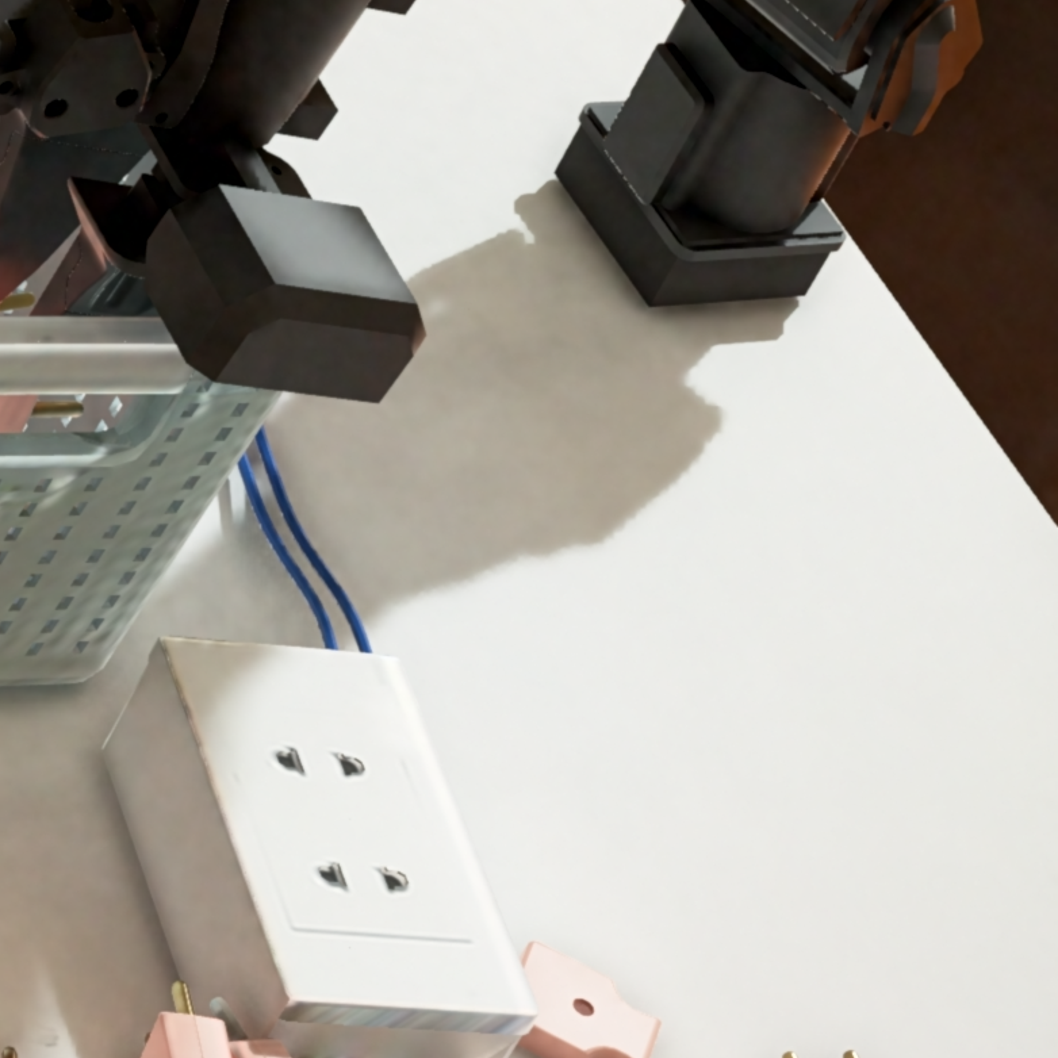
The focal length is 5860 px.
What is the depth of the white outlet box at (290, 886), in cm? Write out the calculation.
True size ~ 8.1 cm
Edges: (165, 936), (463, 818)
Size in pixels = sqrt((463 - 165)**2 + (936 - 818)**2) = 321 px
Distance from the camera = focal length * true size / size in pixels = 5860 * 8.1 / 321 = 147.9 cm
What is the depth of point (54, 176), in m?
1.451
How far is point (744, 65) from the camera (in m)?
1.685
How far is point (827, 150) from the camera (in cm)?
171.2
